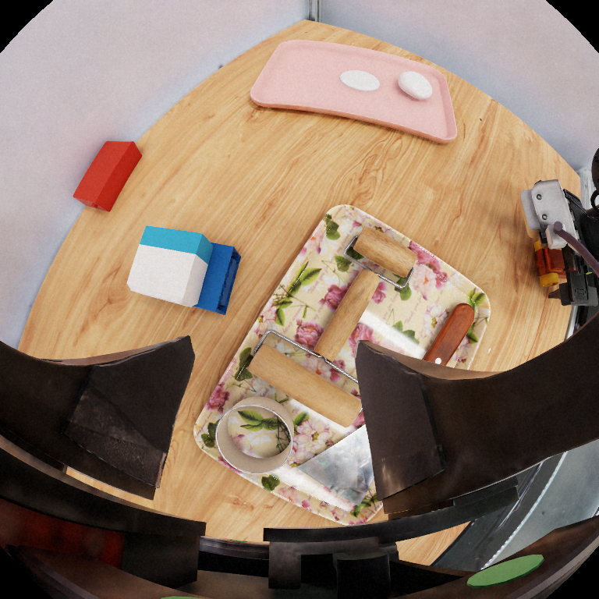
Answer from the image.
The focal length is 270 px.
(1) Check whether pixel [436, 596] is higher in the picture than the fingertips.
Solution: No.
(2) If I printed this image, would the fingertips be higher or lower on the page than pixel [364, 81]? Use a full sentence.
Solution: In the image, the fingertips appear lower than pixel [364, 81].
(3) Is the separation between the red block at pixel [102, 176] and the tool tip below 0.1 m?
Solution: no
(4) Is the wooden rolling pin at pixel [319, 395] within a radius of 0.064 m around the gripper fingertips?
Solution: no
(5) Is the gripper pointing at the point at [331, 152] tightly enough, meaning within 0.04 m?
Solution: no
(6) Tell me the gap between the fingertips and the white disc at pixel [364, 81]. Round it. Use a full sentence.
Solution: The straight-line distance between the gripper tips and the white disc at pixel [364, 81] is 0.42 m.
